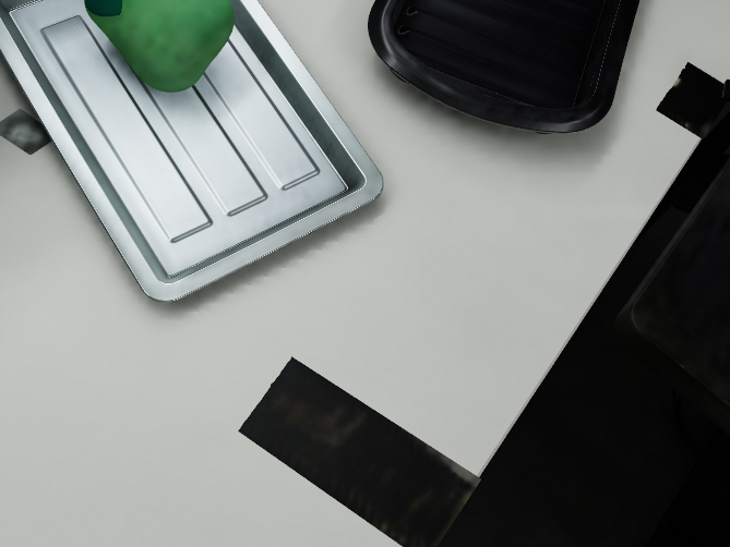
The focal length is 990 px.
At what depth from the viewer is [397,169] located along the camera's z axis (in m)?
0.58

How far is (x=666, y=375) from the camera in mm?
575

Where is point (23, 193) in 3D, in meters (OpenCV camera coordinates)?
(-0.186, -0.044, 0.528)

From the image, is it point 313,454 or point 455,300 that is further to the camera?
point 455,300

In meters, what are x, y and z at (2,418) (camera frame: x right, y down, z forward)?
(-0.177, 0.071, 0.477)

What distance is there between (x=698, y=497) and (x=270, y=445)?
943mm

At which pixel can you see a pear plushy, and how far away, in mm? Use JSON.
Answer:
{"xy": [157, 27], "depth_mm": 520}

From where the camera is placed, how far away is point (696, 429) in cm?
139.4

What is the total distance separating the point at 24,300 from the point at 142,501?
122mm

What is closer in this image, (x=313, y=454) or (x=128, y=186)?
(x=313, y=454)

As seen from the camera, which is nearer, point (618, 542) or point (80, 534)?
point (80, 534)

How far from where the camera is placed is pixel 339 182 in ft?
1.85

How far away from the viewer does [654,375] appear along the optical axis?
1417 mm

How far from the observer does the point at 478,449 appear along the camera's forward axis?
1.693ft

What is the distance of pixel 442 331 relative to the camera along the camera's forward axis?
540mm

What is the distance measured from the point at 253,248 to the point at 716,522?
89.2 cm

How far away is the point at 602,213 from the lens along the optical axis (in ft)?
1.94

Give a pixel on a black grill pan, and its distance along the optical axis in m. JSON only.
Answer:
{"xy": [551, 33], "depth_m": 0.637}

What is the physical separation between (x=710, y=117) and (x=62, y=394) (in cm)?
43.1
